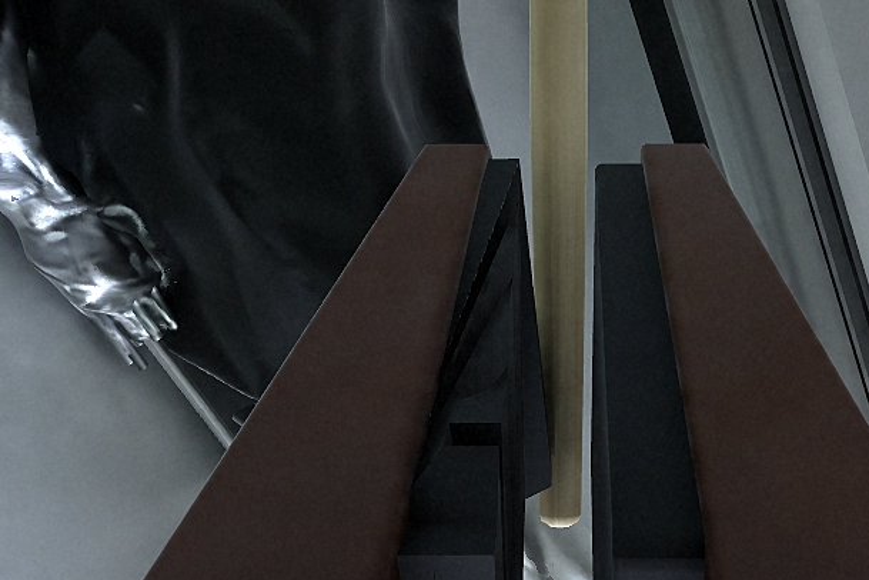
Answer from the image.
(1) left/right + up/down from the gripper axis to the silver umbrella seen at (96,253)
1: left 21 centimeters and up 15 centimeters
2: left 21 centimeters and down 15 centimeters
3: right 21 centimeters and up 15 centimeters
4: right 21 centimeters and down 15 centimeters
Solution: 2
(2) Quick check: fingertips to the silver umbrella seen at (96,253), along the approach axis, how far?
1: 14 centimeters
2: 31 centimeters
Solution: 2
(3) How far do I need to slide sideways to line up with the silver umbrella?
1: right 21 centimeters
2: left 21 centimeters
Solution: 2
